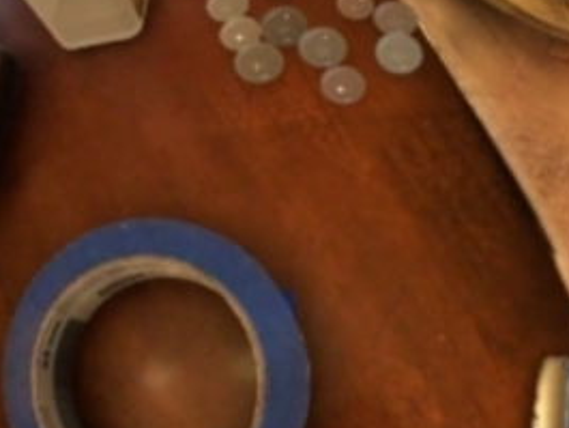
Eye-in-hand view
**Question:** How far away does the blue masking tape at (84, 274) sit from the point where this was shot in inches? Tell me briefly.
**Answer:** Somewhere near 6.2 in.

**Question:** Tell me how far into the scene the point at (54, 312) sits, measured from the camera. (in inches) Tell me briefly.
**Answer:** 6.1 in or so.

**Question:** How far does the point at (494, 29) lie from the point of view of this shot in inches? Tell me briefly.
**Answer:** Roughly 8.2 in from the viewpoint.

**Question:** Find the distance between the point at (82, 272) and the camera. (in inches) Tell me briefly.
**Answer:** The depth is 6.2 in.

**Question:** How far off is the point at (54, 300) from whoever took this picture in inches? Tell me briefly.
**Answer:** 6.1 in.

